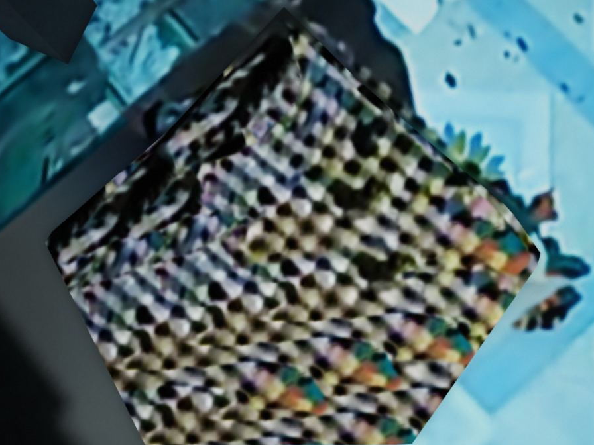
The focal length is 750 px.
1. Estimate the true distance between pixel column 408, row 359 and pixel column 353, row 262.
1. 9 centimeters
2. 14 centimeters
1. 9 centimeters
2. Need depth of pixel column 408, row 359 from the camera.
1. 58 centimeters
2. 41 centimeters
1. 58 centimeters
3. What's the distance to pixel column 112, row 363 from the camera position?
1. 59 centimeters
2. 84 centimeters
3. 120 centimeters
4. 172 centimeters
1. 59 centimeters
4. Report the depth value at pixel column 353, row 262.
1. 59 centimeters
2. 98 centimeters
1. 59 centimeters
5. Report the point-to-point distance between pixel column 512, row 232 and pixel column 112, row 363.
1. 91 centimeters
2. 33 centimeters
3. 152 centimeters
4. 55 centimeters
2. 33 centimeters
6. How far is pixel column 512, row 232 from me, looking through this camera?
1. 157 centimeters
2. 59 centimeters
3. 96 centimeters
2. 59 centimeters
